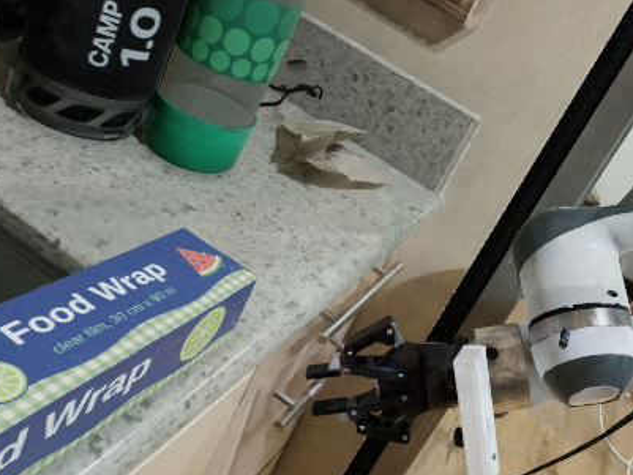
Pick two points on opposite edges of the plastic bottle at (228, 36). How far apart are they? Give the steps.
Physical size: about 8.3 cm
Edge pixels: (181, 17), (280, 58)
Size in pixels = sqrt((280 - 181)^2 + (58 - 17)^2) = 107 px
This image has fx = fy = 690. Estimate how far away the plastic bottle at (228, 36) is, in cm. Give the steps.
Distance = focal length * physical size / size in pixels = 690 * 8.3 / 107 = 53.5 cm
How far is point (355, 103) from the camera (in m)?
0.821
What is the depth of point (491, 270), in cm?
89.3
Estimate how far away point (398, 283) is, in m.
0.882
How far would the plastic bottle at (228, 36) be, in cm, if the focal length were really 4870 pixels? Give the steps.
Distance = focal length * physical size / size in pixels = 4870 * 8.3 / 107 = 377.8 cm
